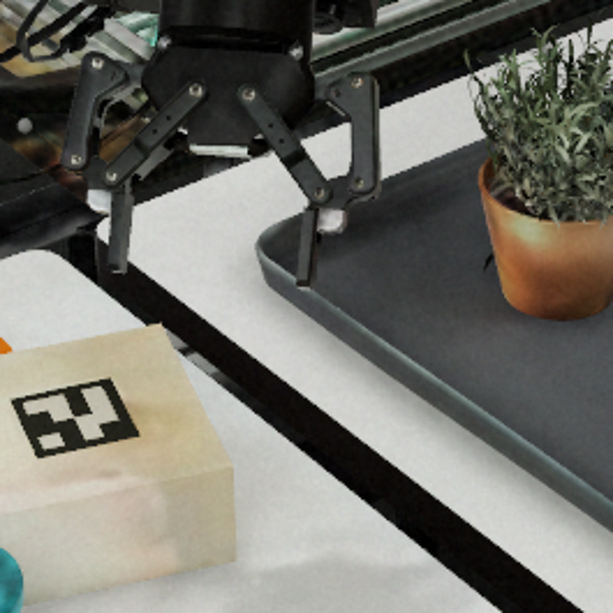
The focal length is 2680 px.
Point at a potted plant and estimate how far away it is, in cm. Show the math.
Position in the image: (574, 225)
Opposite edges: (582, 46), (606, 307)
Size in the image = √((606 - 582)² + (307 - 46)²) = 262 px
True size ≈ 14.5 cm
Distance from the camera = focal length · true size / size in the image = 2680 · 14.5 / 262 = 148.3 cm
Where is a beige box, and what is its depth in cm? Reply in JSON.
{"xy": [72, 459], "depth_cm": 132.4}
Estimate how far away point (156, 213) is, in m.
1.606
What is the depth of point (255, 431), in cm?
143.6
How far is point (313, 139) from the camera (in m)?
1.668
